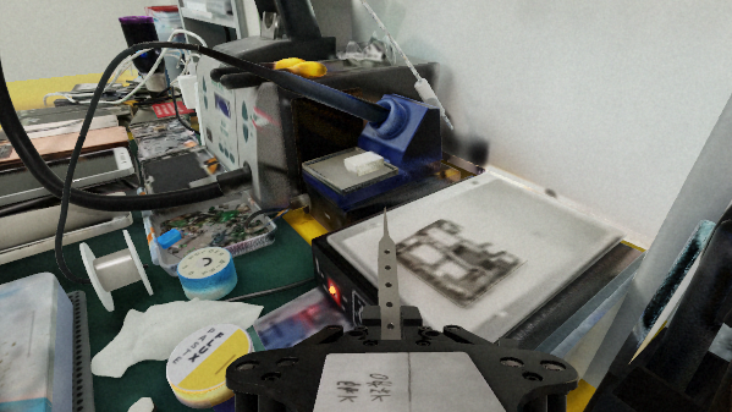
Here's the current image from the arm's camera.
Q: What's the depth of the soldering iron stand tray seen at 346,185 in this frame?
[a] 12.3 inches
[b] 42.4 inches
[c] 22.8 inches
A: [a] 12.3 inches
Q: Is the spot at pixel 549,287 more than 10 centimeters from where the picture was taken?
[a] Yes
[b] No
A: [a] Yes
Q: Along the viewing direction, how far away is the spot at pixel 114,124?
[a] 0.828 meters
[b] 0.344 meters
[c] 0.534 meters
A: [c] 0.534 meters
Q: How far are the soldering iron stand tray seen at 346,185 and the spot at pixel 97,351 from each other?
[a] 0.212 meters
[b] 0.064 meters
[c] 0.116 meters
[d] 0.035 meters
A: [a] 0.212 meters
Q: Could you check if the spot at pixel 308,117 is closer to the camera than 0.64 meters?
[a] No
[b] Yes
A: [b] Yes
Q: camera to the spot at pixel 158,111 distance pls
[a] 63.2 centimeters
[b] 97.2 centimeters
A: [a] 63.2 centimeters
